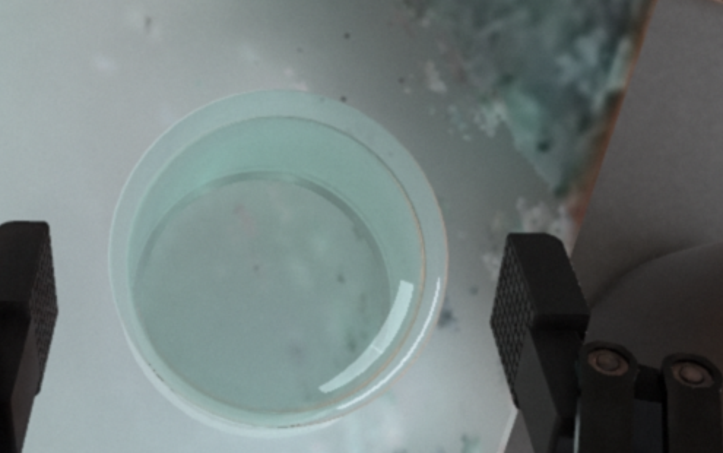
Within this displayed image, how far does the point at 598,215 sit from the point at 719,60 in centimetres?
12.4

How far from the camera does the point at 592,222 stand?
0.667 metres

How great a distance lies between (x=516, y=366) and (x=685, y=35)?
57.3 centimetres

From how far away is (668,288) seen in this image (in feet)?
1.824

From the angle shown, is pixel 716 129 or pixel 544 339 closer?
pixel 544 339

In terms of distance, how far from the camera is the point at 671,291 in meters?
0.549

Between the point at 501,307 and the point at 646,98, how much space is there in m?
0.542

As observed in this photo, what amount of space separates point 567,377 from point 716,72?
1.918 feet

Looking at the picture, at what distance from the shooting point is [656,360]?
526mm

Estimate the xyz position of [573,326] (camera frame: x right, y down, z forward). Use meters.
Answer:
(0.028, 0.013, 0.153)

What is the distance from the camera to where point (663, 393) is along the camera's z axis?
143mm

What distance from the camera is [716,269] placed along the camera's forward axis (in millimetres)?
514

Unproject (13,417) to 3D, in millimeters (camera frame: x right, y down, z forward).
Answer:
(-45, 25, 135)

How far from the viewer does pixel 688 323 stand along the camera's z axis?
503 millimetres

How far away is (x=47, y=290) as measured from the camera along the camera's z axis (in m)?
0.158

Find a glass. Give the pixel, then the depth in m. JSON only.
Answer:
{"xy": [275, 225], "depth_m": 0.163}
